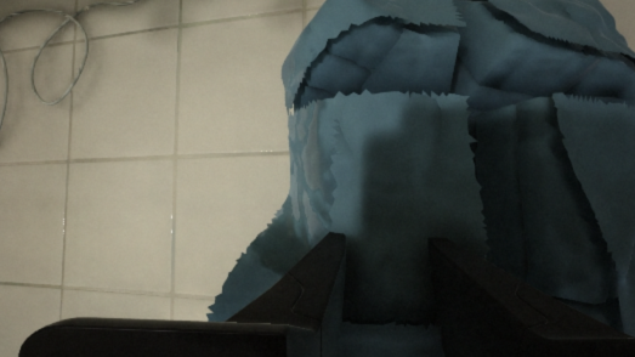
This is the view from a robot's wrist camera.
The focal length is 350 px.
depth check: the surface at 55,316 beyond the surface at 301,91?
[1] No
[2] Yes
2
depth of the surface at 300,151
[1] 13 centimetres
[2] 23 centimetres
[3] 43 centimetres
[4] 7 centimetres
1
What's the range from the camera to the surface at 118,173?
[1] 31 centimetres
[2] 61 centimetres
1
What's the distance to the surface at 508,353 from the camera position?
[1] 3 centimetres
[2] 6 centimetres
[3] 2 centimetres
2
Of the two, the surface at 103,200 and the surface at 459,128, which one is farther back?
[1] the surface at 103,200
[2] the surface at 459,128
1
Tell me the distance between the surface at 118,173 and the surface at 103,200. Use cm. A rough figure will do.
3 centimetres
